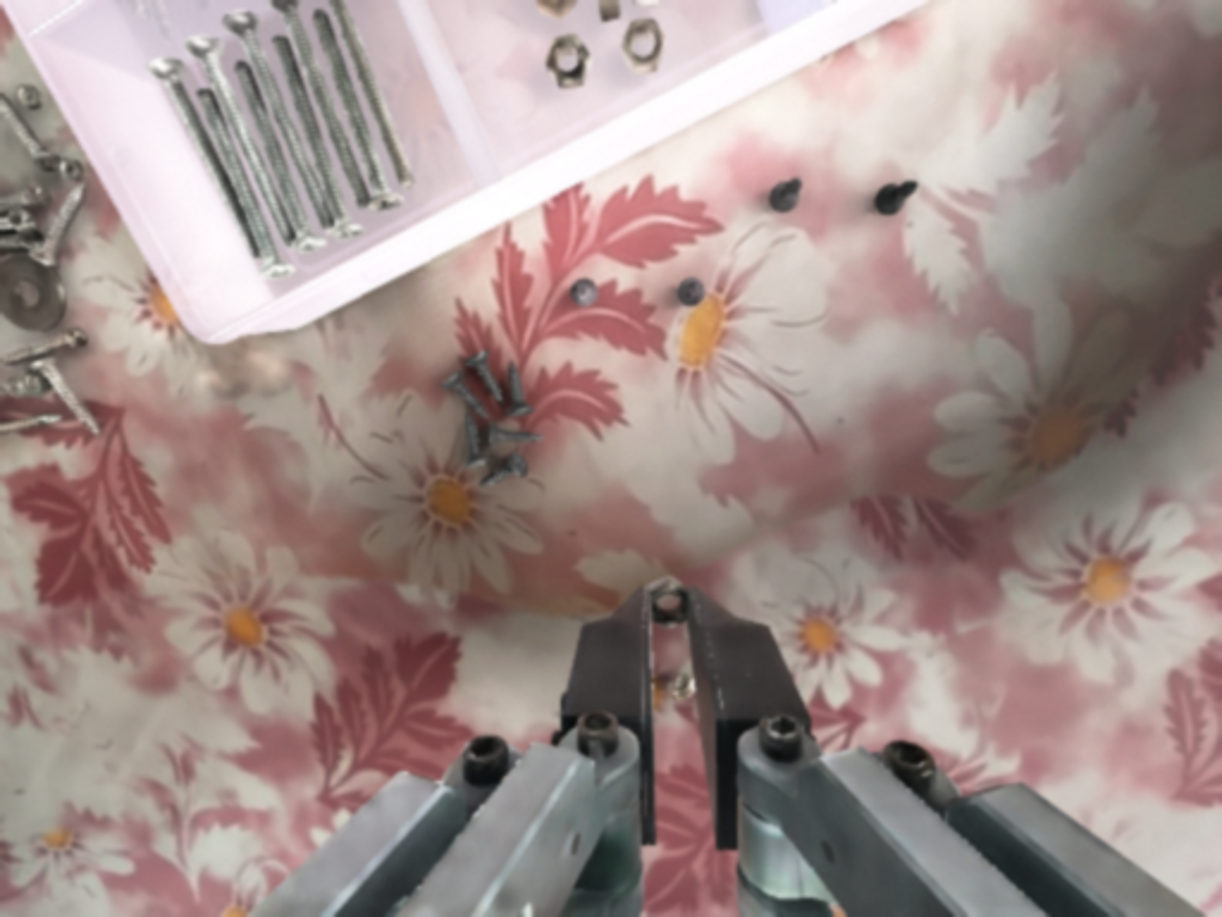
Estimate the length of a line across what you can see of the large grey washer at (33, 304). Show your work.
True size: about 2.2 cm
Opposite edges: (33, 257), (33, 331)
Size in pixels = 331 - 257 = 74 px
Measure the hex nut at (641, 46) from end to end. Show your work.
True size: about 1.2 cm
Opposite edges: (620, 46), (665, 46)
Size in pixels = 665 - 620 = 45 px
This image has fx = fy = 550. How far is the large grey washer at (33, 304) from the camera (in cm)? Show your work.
Depth = focal length * true size / size in pixels = 550 * 2.2 / 74 = 16.4 cm
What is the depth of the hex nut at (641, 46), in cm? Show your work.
Depth = focal length * true size / size in pixels = 550 * 1.2 / 45 = 14.7 cm
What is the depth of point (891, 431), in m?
0.163
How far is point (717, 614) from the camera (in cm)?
10.6
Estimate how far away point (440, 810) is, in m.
0.051
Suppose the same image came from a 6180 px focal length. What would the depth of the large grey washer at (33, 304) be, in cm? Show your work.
Depth = focal length * true size / size in pixels = 6180 * 2.2 / 74 = 183.7 cm
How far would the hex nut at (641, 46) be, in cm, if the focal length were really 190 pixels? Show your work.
Depth = focal length * true size / size in pixels = 190 * 1.2 / 45 = 5.1 cm
